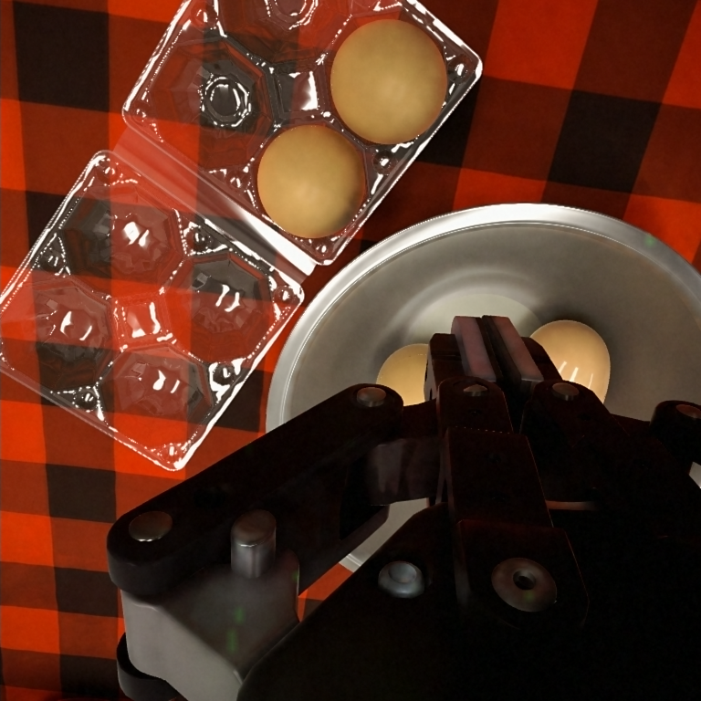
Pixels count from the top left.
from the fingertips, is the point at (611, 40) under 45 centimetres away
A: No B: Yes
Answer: B: Yes
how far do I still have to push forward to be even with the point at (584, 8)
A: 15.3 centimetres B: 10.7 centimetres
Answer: A: 15.3 centimetres
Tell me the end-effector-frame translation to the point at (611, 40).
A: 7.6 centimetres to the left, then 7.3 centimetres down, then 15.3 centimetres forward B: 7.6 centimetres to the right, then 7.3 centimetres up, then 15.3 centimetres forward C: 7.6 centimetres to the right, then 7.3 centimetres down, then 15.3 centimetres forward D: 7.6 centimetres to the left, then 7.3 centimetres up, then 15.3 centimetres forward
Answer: B: 7.6 centimetres to the right, then 7.3 centimetres up, then 15.3 centimetres forward
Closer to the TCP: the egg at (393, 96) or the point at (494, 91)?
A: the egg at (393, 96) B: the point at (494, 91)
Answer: A: the egg at (393, 96)
